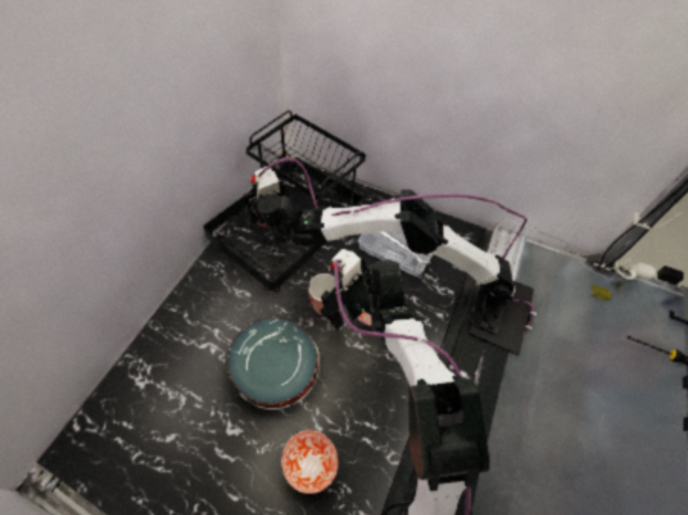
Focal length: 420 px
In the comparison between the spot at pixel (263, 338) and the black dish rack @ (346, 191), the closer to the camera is the spot at pixel (263, 338).
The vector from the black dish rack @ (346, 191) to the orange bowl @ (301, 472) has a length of 78.1 centimetres.
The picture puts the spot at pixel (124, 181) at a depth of 79.2 centimetres.
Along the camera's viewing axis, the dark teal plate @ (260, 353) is 100.8 centimetres out.
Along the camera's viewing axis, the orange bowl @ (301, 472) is 89.9 centimetres out.
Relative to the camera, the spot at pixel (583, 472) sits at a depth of 97.3 centimetres.
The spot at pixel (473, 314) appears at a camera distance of 114.6 centimetres.
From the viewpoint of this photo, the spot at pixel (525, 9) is 81.8 centimetres away.
